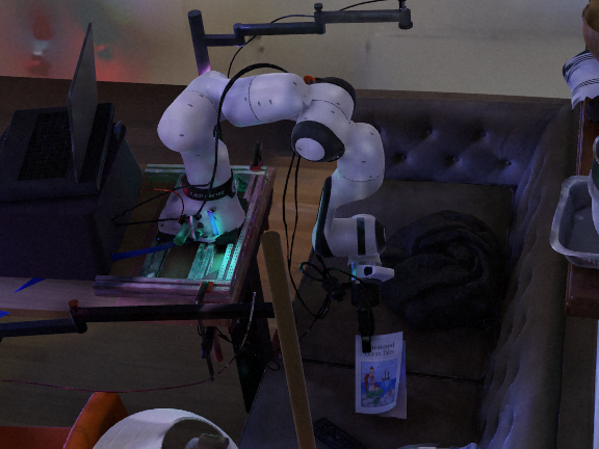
### For this image, determine the depth of the book near x=387, y=376. Answer in feet. Number only.
8.2

### What's the distance to the dark grey blanket near x=454, y=259 from the camera position? Answer in feet. Number only.
9.1

### Is the spot at pixel x=252, y=114 or is the spot at pixel x=130, y=158 the farther one from the camera?
spot at pixel x=130, y=158

### What's the z-distance of the laptop near x=52, y=161 from the camera? Answer in feet. Number only.
8.3

### Is it the spot at pixel x=347, y=440 or the spot at pixel x=135, y=361 that's closer to the camera?
spot at pixel x=347, y=440

